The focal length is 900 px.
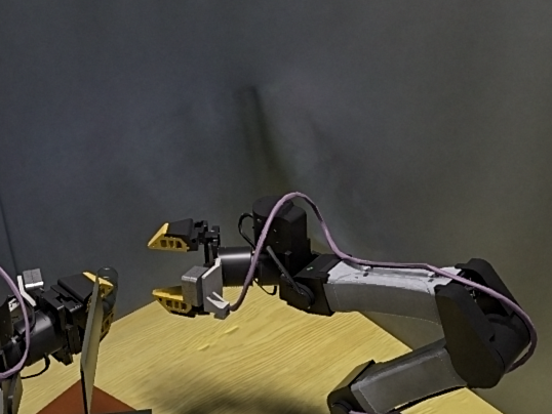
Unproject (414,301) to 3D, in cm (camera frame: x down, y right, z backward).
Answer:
(11.5, 16.7, -110.2)

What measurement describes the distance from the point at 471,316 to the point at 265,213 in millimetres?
309

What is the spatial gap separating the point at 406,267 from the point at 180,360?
52.6 centimetres

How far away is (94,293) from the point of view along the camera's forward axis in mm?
1105

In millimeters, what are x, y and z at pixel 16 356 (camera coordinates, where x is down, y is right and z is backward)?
(182, -315, -1090)

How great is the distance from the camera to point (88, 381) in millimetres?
1027

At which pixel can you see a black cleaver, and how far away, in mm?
[93, 340], 1078 mm

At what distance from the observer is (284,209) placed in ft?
3.968

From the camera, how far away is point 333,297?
117.8cm

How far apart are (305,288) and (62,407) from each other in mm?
460

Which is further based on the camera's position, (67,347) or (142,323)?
(142,323)

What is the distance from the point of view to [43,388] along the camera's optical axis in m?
1.431

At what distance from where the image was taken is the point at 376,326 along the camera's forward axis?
1.578 metres

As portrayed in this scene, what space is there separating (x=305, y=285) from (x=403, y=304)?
0.474ft

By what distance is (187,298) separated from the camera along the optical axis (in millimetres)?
1187

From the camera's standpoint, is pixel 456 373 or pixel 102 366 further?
pixel 102 366

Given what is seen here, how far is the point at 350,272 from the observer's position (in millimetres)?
1171

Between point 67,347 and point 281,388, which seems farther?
point 281,388
